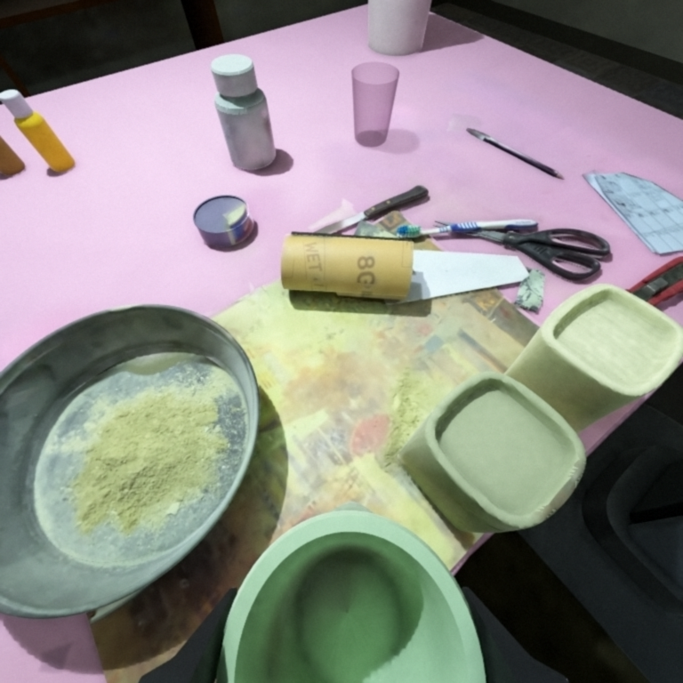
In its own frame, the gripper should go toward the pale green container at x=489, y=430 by 9.2 cm to the right and 2.1 cm up.
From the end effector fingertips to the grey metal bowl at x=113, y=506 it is 23.4 cm.
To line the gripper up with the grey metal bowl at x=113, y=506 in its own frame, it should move 18.4 cm to the left and 5.7 cm down.
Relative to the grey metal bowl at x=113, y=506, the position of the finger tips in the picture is lower.
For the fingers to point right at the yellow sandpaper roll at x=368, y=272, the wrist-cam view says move up.
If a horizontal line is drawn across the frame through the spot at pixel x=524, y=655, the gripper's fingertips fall above it.
